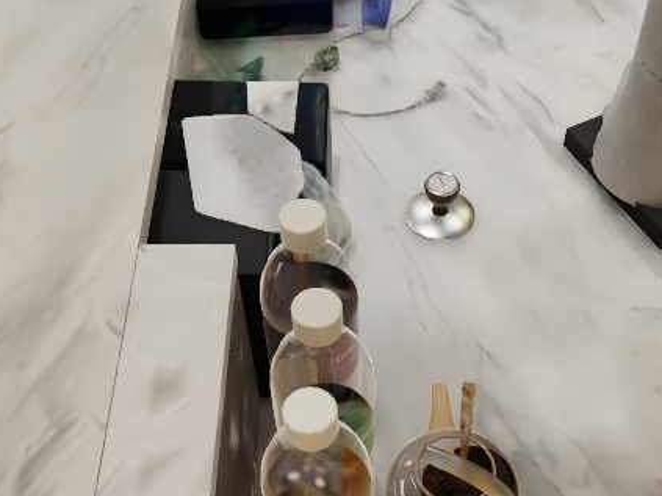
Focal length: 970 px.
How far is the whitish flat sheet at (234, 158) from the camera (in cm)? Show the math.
Real size ≈ 9.3 cm
Edge pixels: (187, 162), (300, 154)
Size in pixels = √((300 - 187)² + (162 - 154)²) = 113 px
Distance = focal length · real size / size in pixels = 970 · 9.3 / 113 = 79.8 cm
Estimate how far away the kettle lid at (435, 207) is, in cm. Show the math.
Real size ≈ 6.3 cm
Edge pixels: (424, 186), (453, 240)
Size in pixels = √((453 - 424)² + (240 - 186)²) = 61 px
Distance = focal length · real size / size in pixels = 970 · 6.3 / 61 = 100.2 cm
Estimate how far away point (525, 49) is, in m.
1.151
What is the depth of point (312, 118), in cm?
94.8
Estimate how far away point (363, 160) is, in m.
1.052
